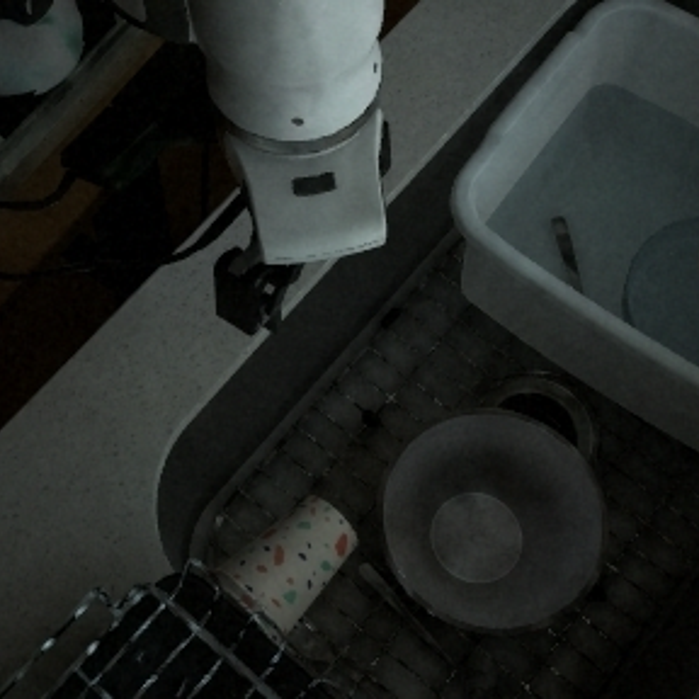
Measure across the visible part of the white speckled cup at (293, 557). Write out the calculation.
Actual span: about 6.8 cm
Edges: (263, 531), (324, 584)
Span in the image = sqrt((324 - 263)^2 + (584 - 531)^2) = 81 px
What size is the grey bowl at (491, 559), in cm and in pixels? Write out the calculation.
Actual span: about 19.6 cm
Edges: (376, 521), (609, 521)
Span in the image = 609 - 376 = 233 px
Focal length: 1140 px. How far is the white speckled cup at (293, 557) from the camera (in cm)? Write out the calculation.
Depth = focal length * actual span / span in the image = 1140 * 6.8 / 81 = 95.7 cm
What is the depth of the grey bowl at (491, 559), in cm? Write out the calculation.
Depth = focal length * actual span / span in the image = 1140 * 19.6 / 233 = 95.9 cm
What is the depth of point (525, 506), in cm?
104.3
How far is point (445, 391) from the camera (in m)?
1.120
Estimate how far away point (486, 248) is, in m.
0.954
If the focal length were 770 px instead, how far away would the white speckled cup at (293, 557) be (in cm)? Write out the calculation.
Depth = focal length * actual span / span in the image = 770 * 6.8 / 81 = 64.6 cm
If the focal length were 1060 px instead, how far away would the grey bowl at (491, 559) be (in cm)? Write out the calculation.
Depth = focal length * actual span / span in the image = 1060 * 19.6 / 233 = 89.2 cm
